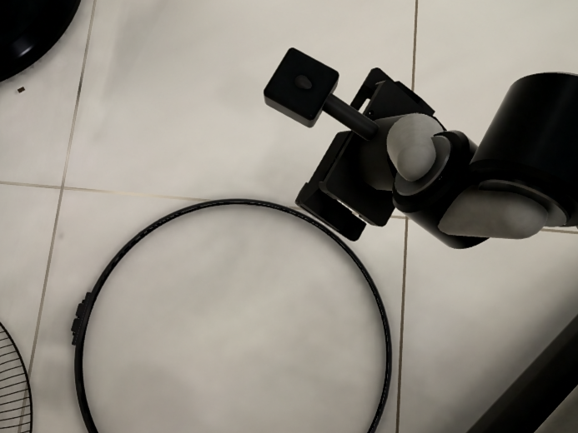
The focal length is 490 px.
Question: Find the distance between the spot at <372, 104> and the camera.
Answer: 38.5 centimeters

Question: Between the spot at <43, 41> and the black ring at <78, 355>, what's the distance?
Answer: 35.6 centimeters

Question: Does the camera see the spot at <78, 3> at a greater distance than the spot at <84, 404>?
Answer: yes

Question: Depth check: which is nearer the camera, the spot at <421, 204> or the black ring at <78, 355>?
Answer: the spot at <421, 204>

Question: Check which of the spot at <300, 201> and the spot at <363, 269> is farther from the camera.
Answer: the spot at <363, 269>

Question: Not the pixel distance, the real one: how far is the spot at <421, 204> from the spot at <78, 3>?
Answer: 51.7 centimeters

